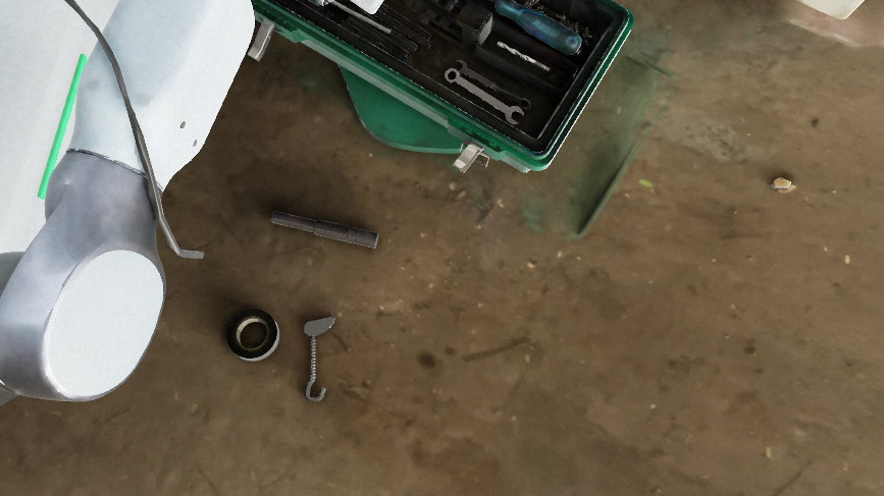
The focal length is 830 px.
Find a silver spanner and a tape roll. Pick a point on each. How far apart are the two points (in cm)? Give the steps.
Silver spanner: at (479, 92), depth ≈ 99.7 cm
Tape roll: at (254, 353), depth ≈ 96.1 cm
Offset across the image ≈ 40.3 cm
Depth offset = 99.7 - 96.1 = 3.6 cm
Distance = √(offset across the image² + depth offset²) = √(40.3² + 3.6²) = 40.5 cm
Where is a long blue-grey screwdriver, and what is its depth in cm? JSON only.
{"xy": [538, 23], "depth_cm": 99.2}
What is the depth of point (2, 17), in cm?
82.1
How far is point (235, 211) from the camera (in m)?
1.043
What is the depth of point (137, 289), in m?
0.544
